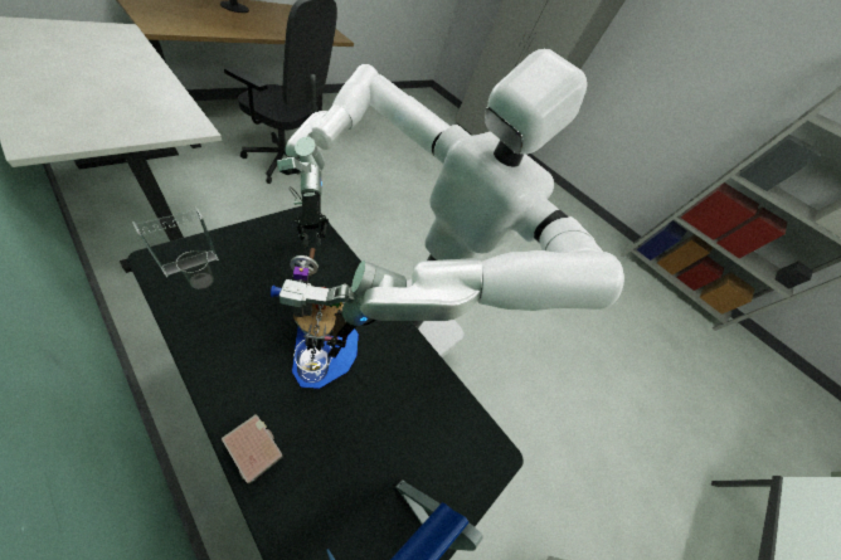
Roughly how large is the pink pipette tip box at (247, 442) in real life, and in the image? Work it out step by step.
Actual size ≈ 11.8 cm
Opposite edges: (237, 426), (266, 469)
Size in the image = sqrt((266 - 237)^2 + (469 - 426)^2) = 52 px
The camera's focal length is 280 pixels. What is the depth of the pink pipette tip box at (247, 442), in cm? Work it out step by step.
Depth = focal length * actual size / size in the image = 280 * 11.8 / 52 = 63.5 cm
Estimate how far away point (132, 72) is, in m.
1.43
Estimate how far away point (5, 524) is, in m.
0.47
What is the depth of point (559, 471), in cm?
158.9
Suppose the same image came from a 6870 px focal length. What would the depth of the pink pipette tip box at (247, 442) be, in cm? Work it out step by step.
Depth = focal length * actual size / size in the image = 6870 * 11.8 / 52 = 1559.0 cm
